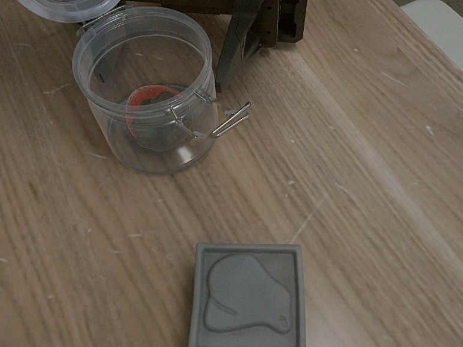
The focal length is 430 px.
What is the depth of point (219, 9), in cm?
33.9
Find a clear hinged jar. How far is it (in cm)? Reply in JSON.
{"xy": [179, 138], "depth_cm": 27.0}
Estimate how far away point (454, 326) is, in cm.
25.9
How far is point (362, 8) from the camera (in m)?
0.39
